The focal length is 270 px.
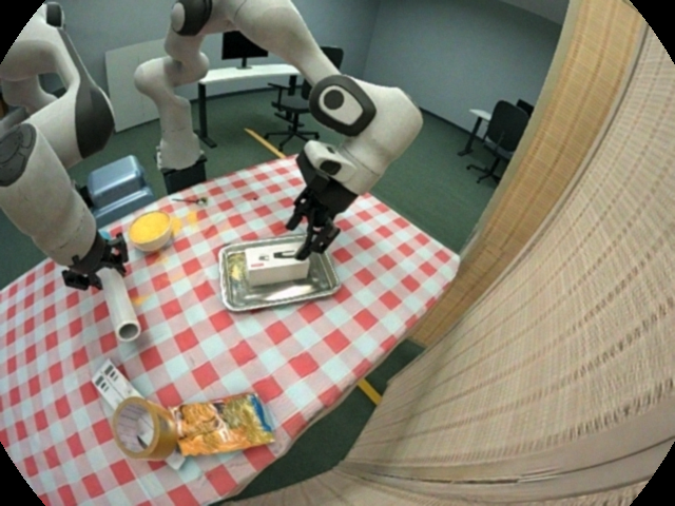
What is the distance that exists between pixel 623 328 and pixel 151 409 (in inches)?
21.46

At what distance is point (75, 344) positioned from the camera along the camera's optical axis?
1.083ft

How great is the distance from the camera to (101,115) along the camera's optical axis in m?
0.20

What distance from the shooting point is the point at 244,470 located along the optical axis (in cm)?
29.1

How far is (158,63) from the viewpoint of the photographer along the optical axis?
1.653ft

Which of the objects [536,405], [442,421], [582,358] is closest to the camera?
[582,358]

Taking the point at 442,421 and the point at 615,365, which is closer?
the point at 615,365

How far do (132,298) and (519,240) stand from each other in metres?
1.07

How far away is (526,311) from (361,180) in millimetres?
349

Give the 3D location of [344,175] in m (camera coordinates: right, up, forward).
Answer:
(0.011, 0.119, 0.397)

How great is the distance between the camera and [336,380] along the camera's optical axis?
1.401ft

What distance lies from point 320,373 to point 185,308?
0.953 ft

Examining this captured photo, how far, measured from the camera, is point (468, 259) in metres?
0.87

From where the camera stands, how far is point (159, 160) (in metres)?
0.79

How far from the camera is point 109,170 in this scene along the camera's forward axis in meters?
0.68

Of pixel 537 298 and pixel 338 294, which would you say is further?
pixel 338 294

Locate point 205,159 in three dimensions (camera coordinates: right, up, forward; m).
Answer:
(-0.475, 0.335, 0.834)
